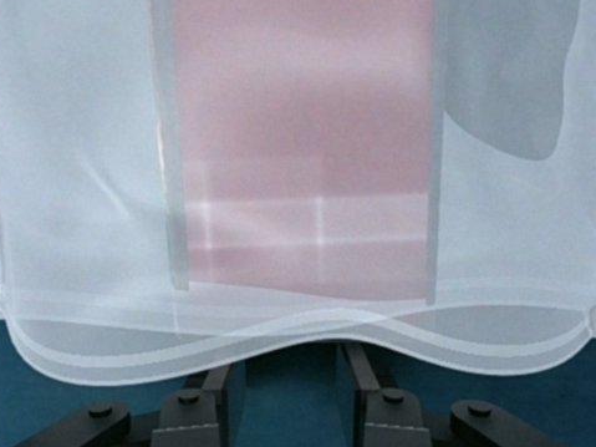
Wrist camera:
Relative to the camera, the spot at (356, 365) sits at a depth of 0.131 meters.
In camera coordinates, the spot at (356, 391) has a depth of 0.117 meters.
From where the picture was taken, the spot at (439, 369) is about 0.162 meters away.
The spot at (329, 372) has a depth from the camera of 0.162 meters.
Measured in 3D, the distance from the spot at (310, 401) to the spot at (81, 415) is 0.083 meters.
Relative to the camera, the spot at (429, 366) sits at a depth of 0.162 meters.
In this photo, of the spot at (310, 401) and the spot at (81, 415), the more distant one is the spot at (310, 401).
